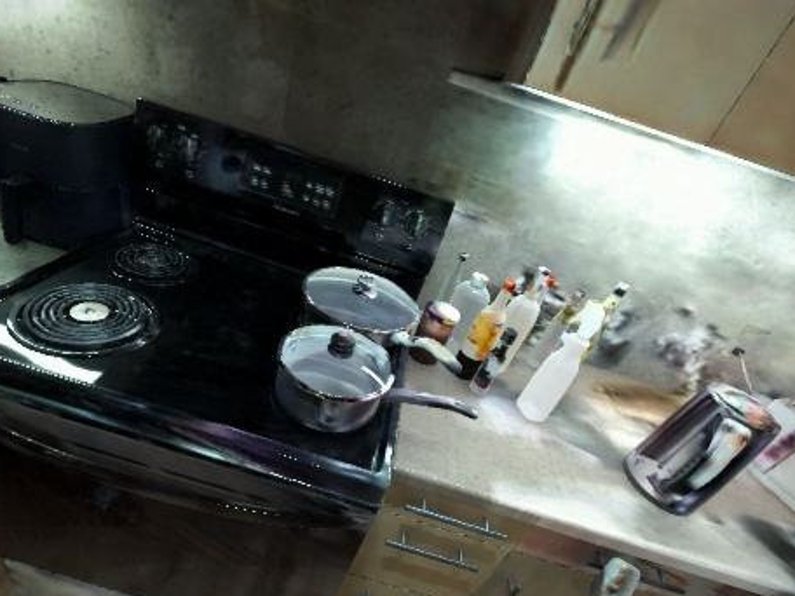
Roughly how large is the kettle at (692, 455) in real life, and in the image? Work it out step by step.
True size ≈ 27.1 cm
Endpoints: (645, 498), (755, 399)
Size in the image = √((755 - 645)² + (498 - 399)²) = 148 px
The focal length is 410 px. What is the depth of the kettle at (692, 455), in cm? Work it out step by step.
Depth = focal length × true size / size in the image = 410 × 27.1 / 148 = 75.1 cm
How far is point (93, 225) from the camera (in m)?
0.957
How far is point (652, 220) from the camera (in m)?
1.001
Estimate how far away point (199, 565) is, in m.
0.835
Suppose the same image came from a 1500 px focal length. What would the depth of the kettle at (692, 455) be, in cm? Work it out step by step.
Depth = focal length × true size / size in the image = 1500 × 27.1 / 148 = 274.7 cm
